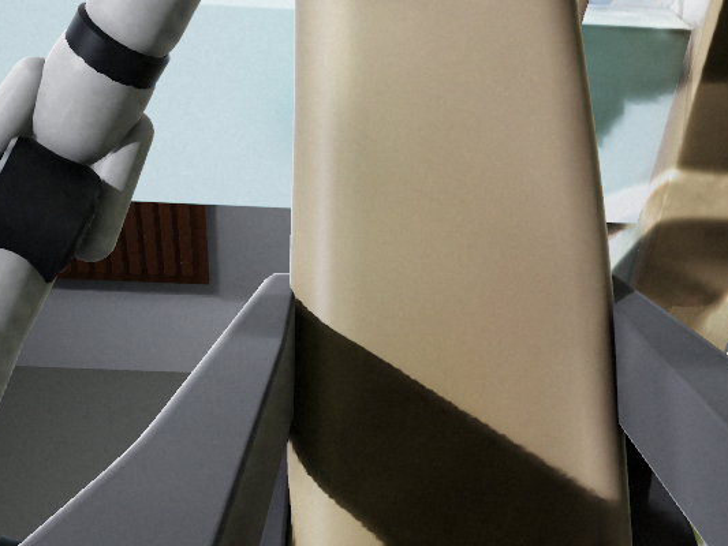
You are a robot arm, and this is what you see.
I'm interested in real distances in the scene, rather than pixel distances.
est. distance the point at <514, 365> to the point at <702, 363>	1.6 centimeters
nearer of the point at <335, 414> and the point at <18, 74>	the point at <335, 414>
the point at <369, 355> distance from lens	7.2 centimeters
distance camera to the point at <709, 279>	97.5 centimeters
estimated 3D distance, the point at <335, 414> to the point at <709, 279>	99.5 centimeters
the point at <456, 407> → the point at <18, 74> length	51.8 centimeters
